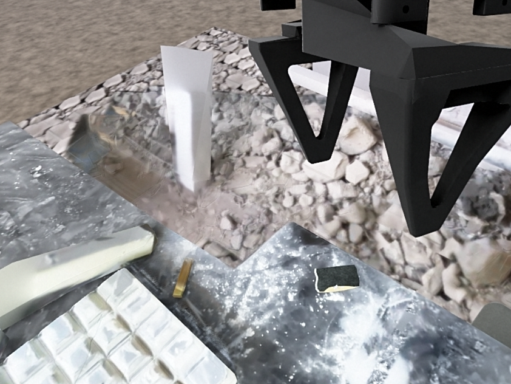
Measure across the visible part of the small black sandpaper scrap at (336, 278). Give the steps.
True size: about 4.2 cm
Endpoints: (316, 281), (358, 276)
Size in the image = sqrt((358 - 316)^2 + (281 - 276)^2) = 42 px
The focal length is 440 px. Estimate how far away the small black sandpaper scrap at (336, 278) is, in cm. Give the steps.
Depth = focal length * true size / size in the image = 440 * 4.2 / 42 = 44.0 cm
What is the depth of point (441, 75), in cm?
13.2
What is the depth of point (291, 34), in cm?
23.7
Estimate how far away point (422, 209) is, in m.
0.175
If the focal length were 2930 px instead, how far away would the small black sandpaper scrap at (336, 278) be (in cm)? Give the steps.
Depth = focal length * true size / size in the image = 2930 * 4.2 / 42 = 293.0 cm
